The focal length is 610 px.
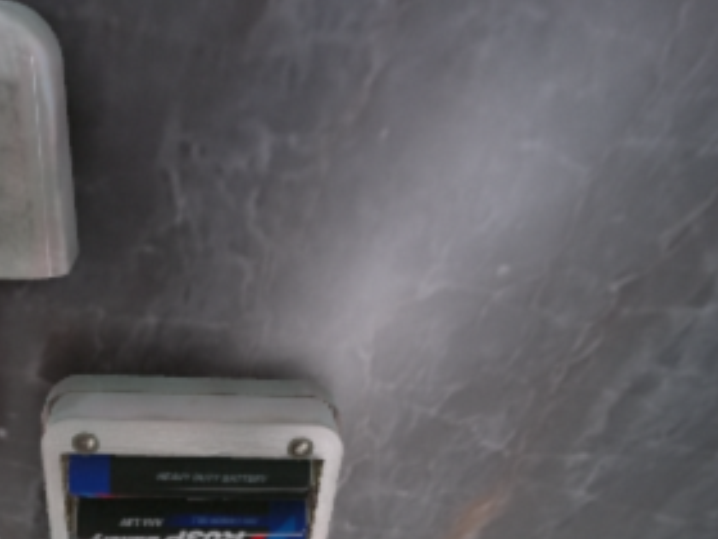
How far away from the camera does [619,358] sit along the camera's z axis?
0.13 meters

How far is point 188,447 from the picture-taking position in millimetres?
97

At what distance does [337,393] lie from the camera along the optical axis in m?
0.12

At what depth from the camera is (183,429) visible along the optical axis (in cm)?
9.5

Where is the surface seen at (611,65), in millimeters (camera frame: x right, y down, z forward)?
(33, -28, 103)

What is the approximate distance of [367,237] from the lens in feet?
0.34

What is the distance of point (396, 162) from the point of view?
0.10 metres

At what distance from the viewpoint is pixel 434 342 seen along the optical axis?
0.379ft

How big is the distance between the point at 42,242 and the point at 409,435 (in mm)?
78

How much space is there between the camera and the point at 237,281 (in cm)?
10.1

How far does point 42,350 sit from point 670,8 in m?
0.11

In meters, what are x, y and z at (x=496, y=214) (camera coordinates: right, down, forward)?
(0.020, -0.008, 0.108)
